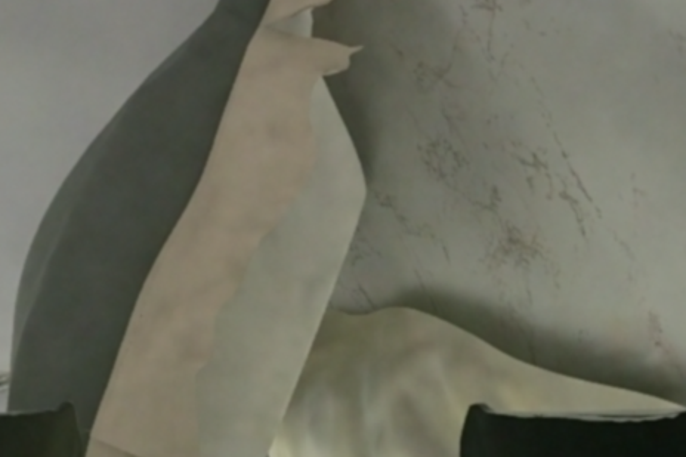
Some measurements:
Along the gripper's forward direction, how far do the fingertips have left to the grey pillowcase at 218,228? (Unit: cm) The grey pillowcase at 218,228 is 9.8 cm ahead.
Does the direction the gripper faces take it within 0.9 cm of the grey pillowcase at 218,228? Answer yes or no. No
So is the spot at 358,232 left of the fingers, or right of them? Right, as far as I can tell.
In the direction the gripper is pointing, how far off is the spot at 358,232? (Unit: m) It's 0.302 m.
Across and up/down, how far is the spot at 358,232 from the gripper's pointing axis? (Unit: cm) It's 7.1 cm right and 11.2 cm down in the gripper's frame.
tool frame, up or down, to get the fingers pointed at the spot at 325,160 Go down.
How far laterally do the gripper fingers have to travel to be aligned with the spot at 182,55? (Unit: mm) 40 mm left, roughly.
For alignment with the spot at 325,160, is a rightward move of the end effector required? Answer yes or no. Yes
